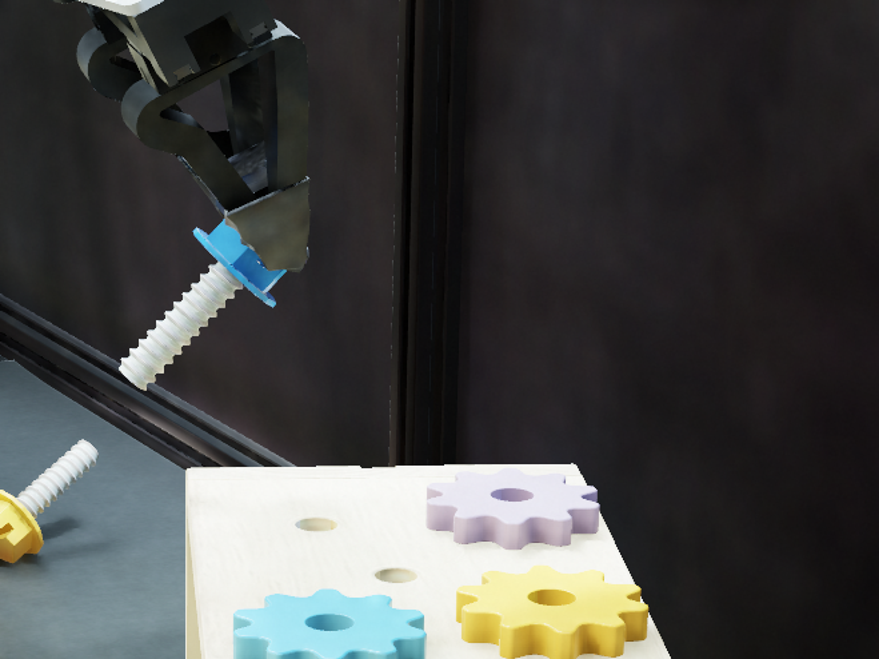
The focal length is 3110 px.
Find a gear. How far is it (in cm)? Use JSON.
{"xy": [586, 624], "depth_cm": 84.5}
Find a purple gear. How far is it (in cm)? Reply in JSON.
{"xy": [531, 502], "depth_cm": 94.3}
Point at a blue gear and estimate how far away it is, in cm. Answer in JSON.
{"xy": [292, 647], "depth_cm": 82.1}
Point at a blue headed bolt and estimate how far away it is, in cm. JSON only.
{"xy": [230, 278], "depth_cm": 96.3}
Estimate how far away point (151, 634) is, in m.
1.206
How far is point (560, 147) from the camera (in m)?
1.142
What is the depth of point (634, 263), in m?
1.112
